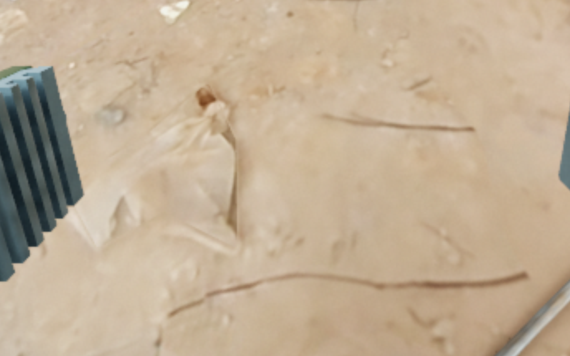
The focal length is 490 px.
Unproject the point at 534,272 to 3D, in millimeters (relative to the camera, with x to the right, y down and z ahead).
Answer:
(153, 56, 297)

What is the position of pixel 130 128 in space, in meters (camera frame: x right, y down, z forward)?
(-0.108, -0.037, 0.352)

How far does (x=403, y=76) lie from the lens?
13.42 inches

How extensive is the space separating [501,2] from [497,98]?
83mm

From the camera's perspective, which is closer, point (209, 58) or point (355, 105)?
point (355, 105)

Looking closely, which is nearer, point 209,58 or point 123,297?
point 123,297

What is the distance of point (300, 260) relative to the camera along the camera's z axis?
30.4 cm

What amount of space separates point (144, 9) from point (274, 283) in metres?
0.237

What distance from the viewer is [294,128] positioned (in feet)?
1.109

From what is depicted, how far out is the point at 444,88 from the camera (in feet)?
1.109

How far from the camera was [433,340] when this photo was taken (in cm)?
29.1

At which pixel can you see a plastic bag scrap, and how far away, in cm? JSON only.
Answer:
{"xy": [184, 171], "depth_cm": 33.6}

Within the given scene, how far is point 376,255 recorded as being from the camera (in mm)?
304

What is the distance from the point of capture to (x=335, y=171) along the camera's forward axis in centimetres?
32.7

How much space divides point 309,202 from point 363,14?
15.5 cm

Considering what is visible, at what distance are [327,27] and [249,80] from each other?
0.073 metres

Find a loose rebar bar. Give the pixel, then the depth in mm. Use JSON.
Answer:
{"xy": [516, 348], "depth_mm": 277}

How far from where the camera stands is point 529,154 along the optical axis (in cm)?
31.8
